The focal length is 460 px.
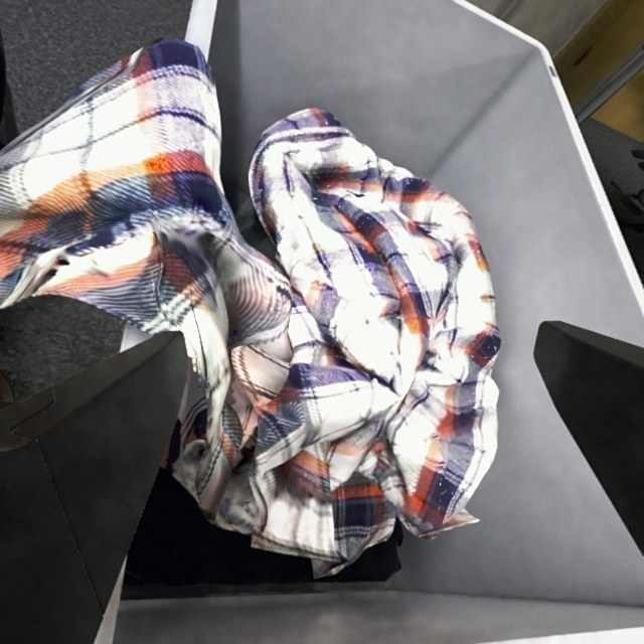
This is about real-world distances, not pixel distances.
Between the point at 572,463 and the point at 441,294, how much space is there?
0.625 ft

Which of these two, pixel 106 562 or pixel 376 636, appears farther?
pixel 376 636

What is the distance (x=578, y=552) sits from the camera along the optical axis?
15.09 inches

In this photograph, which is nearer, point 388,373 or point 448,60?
point 388,373

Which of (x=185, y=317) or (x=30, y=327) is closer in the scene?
(x=185, y=317)

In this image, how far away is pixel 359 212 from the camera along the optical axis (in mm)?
471

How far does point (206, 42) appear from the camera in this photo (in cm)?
29.2

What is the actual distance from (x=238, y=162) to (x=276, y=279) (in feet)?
1.553

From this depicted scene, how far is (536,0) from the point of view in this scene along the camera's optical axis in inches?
62.11

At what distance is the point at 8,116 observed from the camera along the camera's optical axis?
1.574ft

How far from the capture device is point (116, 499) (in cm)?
7.9

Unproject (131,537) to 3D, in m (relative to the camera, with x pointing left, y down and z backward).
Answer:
(0.035, 0.040, -0.084)

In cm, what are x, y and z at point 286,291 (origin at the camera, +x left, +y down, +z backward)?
(2.2, -1.9, -28.7)

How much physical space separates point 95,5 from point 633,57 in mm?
1462

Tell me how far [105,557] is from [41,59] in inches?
56.94

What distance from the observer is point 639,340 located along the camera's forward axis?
1.215ft

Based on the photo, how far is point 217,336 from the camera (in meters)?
0.206
